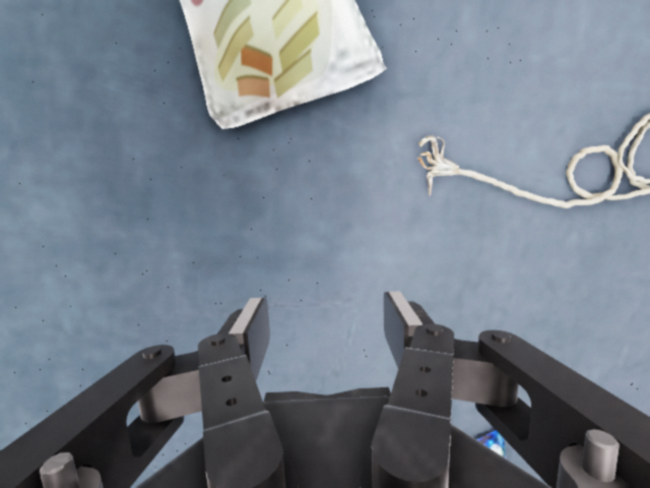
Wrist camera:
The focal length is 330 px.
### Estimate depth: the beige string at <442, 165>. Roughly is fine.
I'd say 0.23 m.

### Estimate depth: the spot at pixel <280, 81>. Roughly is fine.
I'd say 0.20 m.

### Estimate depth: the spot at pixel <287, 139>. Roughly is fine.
I'd say 0.22 m.

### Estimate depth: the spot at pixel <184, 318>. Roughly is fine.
I'd say 0.25 m.

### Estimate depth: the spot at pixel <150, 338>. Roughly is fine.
I'd say 0.26 m.

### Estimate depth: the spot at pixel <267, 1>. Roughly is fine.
I'd say 0.17 m.

